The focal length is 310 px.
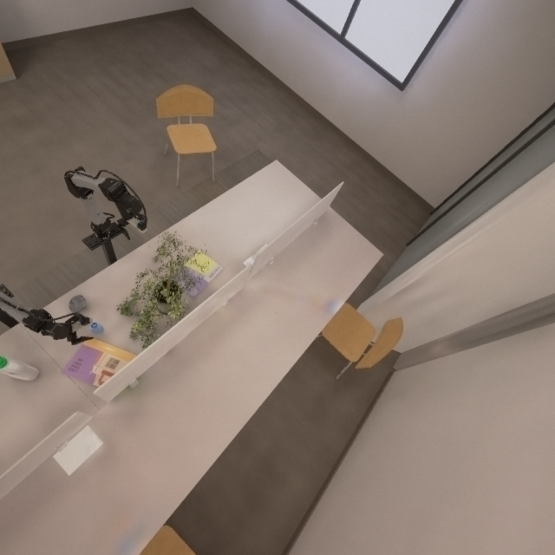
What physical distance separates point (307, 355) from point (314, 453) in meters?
0.724

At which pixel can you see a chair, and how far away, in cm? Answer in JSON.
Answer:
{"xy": [194, 139], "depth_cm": 281.9}

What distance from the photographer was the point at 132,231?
2671 mm

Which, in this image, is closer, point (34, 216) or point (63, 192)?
point (34, 216)

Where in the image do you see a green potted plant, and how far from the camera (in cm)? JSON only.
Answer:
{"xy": [164, 290], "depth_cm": 141.9}

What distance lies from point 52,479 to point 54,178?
7.908 ft

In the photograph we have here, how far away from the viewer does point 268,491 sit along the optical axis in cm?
210.6

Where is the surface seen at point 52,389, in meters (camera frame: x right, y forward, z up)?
(-1.022, 1.416, -0.510)

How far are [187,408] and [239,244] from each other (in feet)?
3.354

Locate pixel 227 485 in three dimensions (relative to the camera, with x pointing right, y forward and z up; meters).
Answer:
(-0.329, 2.057, -1.369)

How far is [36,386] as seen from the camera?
1.406 m

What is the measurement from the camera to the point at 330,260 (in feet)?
7.234

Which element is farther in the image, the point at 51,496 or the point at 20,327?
the point at 20,327

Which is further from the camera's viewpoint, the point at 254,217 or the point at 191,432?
the point at 254,217

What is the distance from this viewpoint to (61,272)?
235.5 centimetres

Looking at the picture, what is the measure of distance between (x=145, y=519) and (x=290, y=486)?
1.146 m

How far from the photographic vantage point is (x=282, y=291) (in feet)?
6.500

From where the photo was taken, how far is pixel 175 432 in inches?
58.20

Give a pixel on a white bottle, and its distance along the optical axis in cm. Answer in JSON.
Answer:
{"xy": [22, 371], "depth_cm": 128.2}

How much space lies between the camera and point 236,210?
2.166 meters
